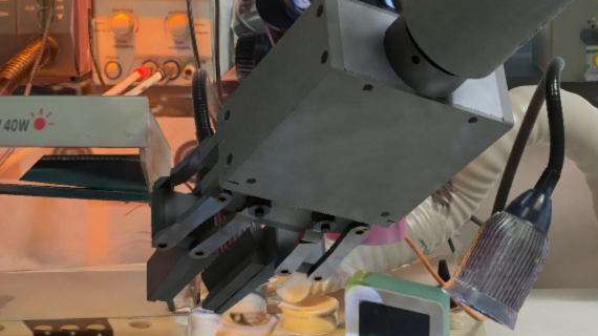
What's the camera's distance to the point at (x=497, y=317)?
Around 0.75 metres
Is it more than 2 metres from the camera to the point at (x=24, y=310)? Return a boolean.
False
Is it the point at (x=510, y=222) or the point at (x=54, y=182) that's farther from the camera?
The point at (x=54, y=182)
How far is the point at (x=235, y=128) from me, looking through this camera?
Around 0.54 metres
